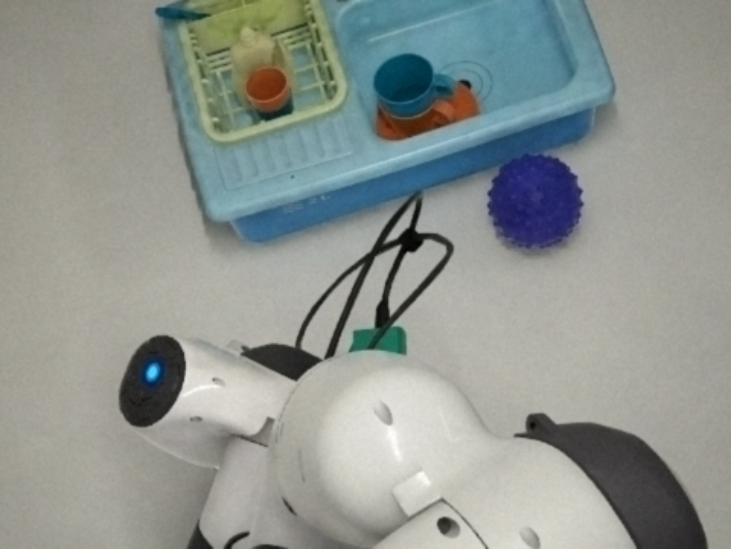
[request] Is the separation between the yellow green dish basket at pixel column 226, row 17 and the camera under 400 cm?
[reply] Yes.
[request] From the yellow green dish basket at pixel column 226, row 17, how far is the blue cup at pixel column 414, row 72 (cm)? Number only.
[reply] 20
[request] What's the spatial distance between the purple ball at pixel column 539, row 195 and the point at column 364, row 37 (cm)? Number only.
[reply] 28
[request] Find the depth of the blue cup at pixel column 414, row 72. Use cm. Number only.
[reply] 177
